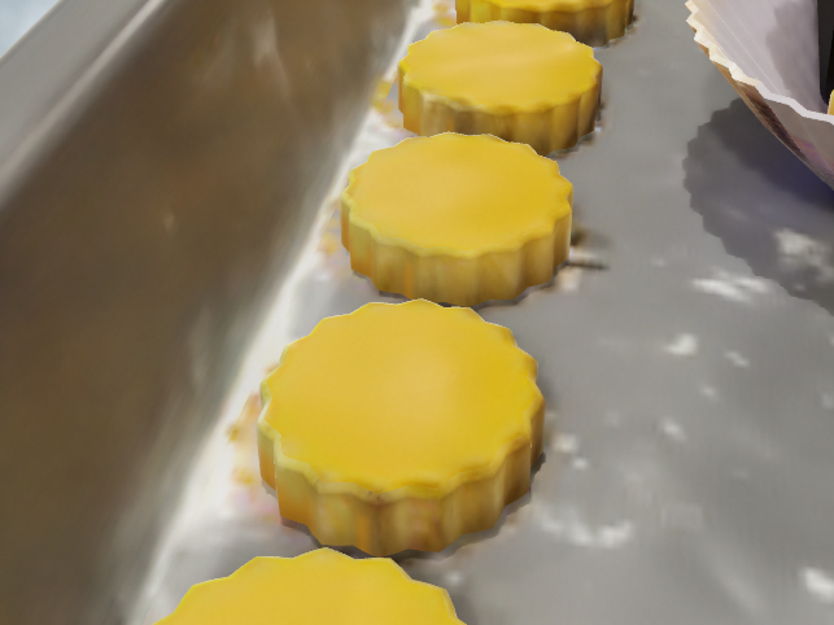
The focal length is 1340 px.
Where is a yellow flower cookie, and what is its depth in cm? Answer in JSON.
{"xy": [468, 230], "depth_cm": 19.3}
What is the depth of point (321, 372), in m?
0.165
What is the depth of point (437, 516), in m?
0.150
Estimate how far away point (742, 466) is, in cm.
16.6
